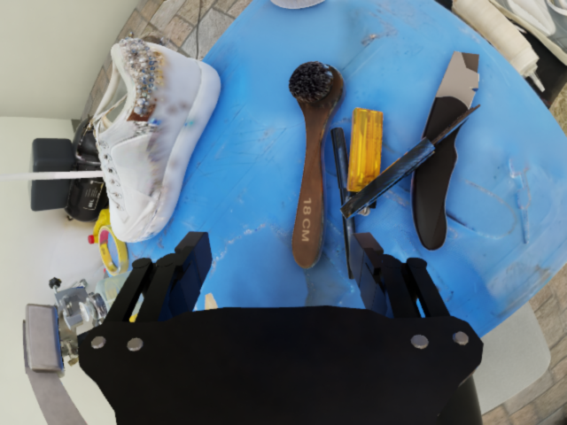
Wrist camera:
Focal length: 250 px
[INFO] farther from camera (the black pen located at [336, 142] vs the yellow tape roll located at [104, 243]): The yellow tape roll
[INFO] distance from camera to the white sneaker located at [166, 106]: 200 mm
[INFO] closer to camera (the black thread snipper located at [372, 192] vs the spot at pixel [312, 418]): The spot at pixel [312, 418]
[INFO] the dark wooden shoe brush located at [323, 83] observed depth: 168 mm
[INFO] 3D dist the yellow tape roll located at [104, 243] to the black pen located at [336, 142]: 447 mm
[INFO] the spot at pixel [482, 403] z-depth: 350 mm
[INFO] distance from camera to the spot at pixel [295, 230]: 208 mm
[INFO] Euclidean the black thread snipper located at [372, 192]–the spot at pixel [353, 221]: 45 mm
